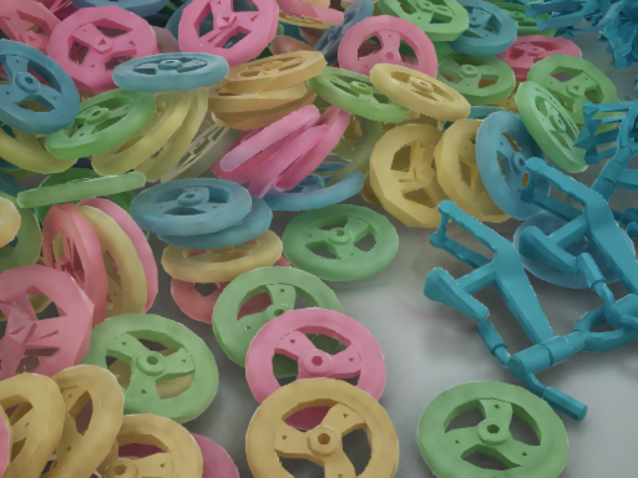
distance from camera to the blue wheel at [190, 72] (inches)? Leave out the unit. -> 9.6
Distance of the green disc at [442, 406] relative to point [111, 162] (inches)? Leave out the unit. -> 4.0
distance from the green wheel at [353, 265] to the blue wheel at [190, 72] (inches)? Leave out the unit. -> 2.5
